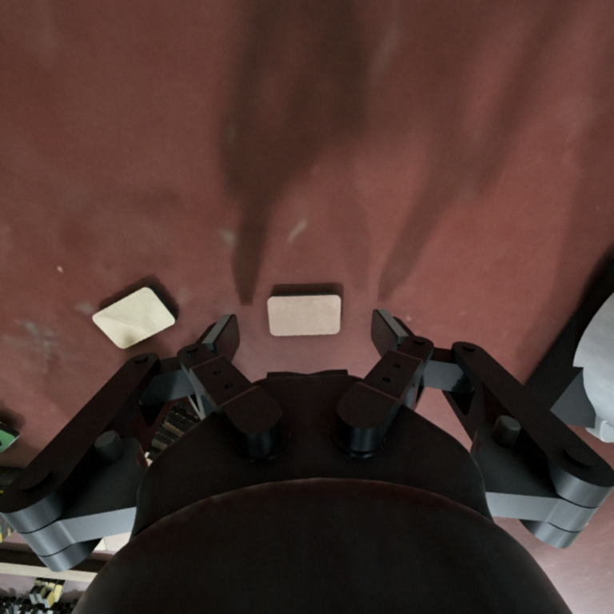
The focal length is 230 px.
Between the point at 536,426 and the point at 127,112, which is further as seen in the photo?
the point at 127,112

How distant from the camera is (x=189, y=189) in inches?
5.10

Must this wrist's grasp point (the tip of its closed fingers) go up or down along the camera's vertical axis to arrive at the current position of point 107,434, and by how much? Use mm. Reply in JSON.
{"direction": "down", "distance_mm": 26}

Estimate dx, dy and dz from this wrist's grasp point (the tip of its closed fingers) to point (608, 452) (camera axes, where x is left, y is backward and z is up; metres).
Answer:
(-0.292, -0.070, -0.131)

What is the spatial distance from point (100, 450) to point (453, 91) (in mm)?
200

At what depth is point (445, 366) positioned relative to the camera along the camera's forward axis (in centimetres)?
9.9

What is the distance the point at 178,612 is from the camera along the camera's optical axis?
2.0 centimetres

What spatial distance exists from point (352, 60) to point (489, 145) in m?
0.08

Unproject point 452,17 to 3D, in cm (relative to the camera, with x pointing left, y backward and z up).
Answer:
(-6.6, -10.6, 13.1)

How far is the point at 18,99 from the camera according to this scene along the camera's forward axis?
4.45 inches

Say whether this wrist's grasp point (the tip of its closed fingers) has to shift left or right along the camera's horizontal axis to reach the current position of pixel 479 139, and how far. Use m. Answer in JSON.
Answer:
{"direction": "right", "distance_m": 0.093}

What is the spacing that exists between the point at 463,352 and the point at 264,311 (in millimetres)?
114

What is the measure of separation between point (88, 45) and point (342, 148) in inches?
4.91

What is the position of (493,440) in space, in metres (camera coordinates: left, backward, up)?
(-0.054, -0.067, -0.038)

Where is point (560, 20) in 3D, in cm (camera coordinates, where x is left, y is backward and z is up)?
(-11.6, -10.7, 13.1)

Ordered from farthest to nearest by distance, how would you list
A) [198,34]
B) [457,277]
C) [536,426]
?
[457,277]
[198,34]
[536,426]

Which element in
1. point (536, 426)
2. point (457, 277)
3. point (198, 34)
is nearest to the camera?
point (536, 426)

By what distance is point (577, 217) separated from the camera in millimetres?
141

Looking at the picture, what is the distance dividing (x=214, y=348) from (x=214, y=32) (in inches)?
5.69

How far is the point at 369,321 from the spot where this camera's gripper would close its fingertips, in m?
0.05

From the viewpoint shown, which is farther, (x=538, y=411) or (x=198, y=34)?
(x=198, y=34)

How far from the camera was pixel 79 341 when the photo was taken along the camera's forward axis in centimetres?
16.4

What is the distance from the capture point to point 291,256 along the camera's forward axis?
0.476 ft

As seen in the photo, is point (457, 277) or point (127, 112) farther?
point (457, 277)

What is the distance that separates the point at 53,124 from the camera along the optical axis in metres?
0.12

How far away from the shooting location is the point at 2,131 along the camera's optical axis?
11.8 cm

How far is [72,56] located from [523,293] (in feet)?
0.92
